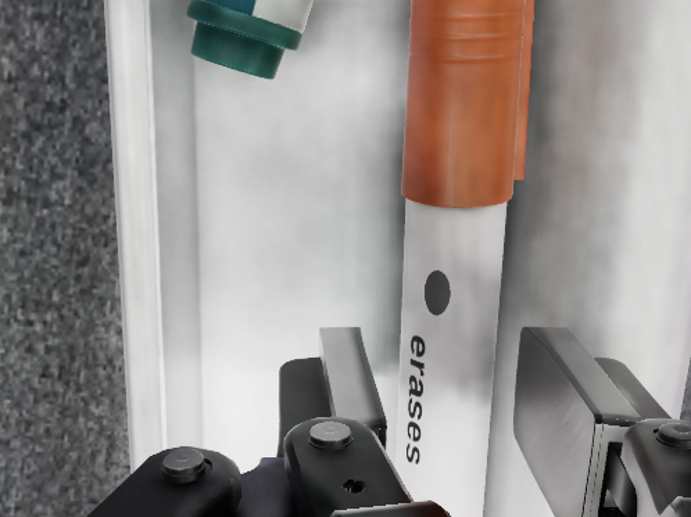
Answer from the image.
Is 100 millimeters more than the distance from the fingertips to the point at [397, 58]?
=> yes
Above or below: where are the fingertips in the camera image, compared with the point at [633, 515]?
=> above
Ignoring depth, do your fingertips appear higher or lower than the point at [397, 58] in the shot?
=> lower
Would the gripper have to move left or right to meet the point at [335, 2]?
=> left
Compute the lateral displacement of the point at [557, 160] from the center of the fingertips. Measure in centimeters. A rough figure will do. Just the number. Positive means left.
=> -2
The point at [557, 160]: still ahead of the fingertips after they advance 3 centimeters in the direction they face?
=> no
